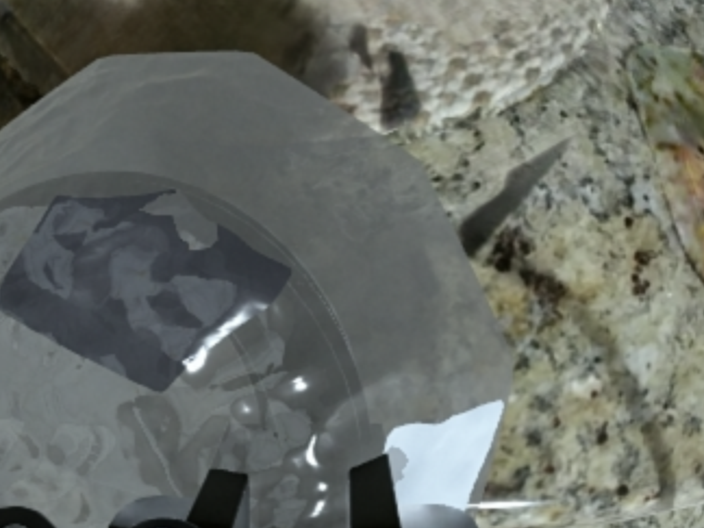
Operator: How far is the surface at <639, 348> from me, looking through this camera in millimetres?
Robot: Approximately 141 mm.
Operator: How far does the surface at <696, 396> lie from the point of view of this shot in millimetres?
Robot: Approximately 135 mm.
Operator: From the camera, how far is the surface at <111, 16> in millimetres?
Robot: Approximately 169 mm.
Operator: Using depth, how far is the surface at <639, 348> from the surface at <696, 396> in millimetres?
Robot: Approximately 30 mm.
Operator: What's the range from the camera to the surface at <566, 266> in millimetres?
Robot: Approximately 149 mm.
